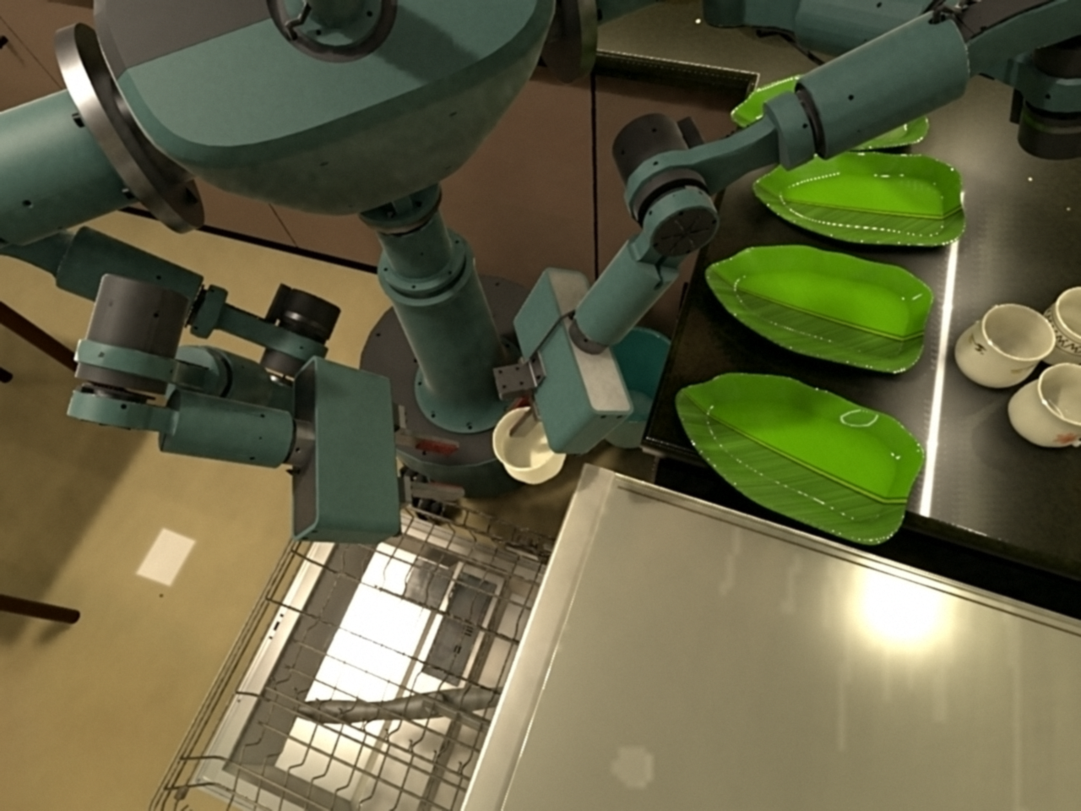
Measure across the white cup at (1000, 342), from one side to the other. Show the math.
Real span ≈ 7.2 cm
Opposite edges: (979, 321), (1031, 372)
Apparent span = sqrt((1031 - 979)^2 + (372 - 321)^2) = 73 px
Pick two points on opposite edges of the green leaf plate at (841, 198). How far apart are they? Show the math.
Real span ≈ 24.1 cm
Opposite edges: (754, 193), (960, 201)
Apparent span = sqrt((960 - 754)^2 + (201 - 193)^2) = 206 px
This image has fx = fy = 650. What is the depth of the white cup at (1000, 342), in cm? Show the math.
Distance = focal length * real span / apparent span = 650 * 7.2 / 73 = 64.1 cm
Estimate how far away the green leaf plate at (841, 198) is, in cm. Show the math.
Distance = focal length * real span / apparent span = 650 * 24.1 / 206 = 76.0 cm
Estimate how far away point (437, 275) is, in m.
1.014
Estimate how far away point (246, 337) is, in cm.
70.1
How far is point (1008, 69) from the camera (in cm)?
47.2
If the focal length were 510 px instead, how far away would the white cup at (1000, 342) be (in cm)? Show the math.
Distance = focal length * real span / apparent span = 510 * 7.2 / 73 = 50.3 cm
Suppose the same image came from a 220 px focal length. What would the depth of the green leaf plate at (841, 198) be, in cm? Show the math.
Distance = focal length * real span / apparent span = 220 * 24.1 / 206 = 25.7 cm
